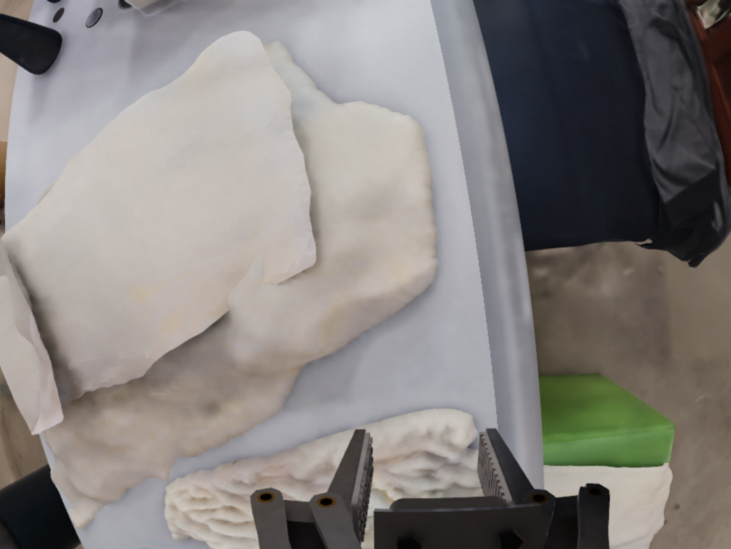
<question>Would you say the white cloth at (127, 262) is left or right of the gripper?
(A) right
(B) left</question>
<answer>B</answer>
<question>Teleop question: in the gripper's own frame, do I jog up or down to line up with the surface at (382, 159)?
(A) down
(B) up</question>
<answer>B</answer>
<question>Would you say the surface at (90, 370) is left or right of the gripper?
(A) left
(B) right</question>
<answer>A</answer>
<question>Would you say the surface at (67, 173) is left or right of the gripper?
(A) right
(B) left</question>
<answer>B</answer>
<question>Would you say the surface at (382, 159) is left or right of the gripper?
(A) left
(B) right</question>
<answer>A</answer>
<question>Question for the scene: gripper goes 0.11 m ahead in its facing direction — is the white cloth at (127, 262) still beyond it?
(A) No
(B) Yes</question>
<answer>A</answer>
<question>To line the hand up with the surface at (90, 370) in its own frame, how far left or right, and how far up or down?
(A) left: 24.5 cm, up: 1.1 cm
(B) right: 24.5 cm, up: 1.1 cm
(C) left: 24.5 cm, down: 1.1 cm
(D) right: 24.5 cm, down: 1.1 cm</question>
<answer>A</answer>
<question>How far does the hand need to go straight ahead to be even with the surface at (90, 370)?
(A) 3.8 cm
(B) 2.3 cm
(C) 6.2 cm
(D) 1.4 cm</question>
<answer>C</answer>
